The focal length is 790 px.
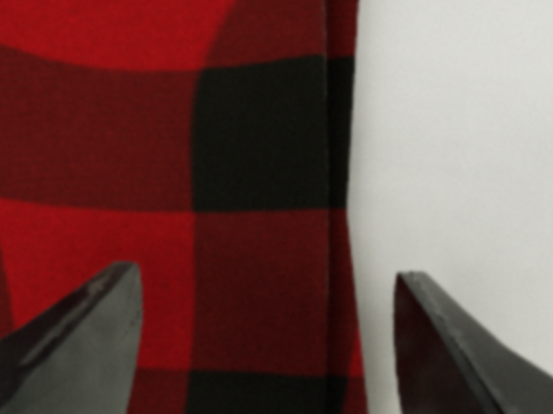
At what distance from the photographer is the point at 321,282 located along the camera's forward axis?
0.650ft

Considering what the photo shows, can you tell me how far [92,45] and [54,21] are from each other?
0.012 meters

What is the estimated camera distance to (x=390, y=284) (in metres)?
0.211

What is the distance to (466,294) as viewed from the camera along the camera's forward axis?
210mm

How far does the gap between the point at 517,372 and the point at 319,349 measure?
0.353 ft

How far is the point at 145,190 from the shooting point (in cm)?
19.6

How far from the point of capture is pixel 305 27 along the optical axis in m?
0.192

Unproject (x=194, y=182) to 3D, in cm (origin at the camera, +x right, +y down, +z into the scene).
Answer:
(-2.0, -0.6, 19.5)

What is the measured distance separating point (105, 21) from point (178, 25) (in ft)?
0.062

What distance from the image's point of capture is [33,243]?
197 mm

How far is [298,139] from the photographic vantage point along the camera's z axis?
0.196m

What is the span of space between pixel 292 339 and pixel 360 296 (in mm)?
24

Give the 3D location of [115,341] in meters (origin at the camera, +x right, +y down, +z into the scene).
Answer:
(-0.026, 0.021, 0.126)

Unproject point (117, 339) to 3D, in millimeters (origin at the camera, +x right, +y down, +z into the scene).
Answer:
(-26, 21, 127)

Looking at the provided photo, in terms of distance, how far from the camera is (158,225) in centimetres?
19.6

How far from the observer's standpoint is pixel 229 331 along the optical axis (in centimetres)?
19.8
